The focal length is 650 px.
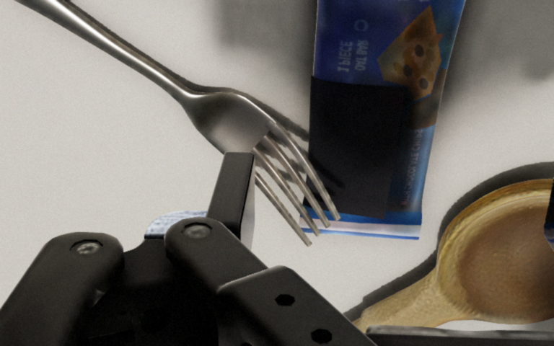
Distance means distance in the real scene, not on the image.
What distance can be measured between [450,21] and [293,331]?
143 millimetres

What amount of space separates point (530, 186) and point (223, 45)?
12.1 cm

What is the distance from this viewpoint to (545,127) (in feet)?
0.769

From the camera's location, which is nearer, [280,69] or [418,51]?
[418,51]

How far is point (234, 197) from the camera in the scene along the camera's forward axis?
0.136 metres

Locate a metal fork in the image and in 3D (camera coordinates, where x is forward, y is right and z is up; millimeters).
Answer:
(213, 114), at (237, -23, 21)

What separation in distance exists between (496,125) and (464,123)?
0.038ft

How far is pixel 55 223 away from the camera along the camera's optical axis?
28.2 centimetres

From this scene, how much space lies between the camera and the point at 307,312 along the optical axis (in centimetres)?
8.9

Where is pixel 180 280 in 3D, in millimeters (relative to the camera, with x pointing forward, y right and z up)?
(114, -17, -19)

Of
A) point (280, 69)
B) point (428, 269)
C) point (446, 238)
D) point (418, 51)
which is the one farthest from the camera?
point (428, 269)

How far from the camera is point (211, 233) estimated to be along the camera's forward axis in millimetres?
116

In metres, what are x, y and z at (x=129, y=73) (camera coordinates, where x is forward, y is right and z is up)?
(0.232, -0.053, 0.036)

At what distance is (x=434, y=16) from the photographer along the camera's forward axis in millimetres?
199

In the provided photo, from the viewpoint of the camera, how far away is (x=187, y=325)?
118 mm

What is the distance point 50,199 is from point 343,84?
5.41 inches

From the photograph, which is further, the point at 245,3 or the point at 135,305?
the point at 245,3

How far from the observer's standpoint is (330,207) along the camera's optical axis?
22.7 cm
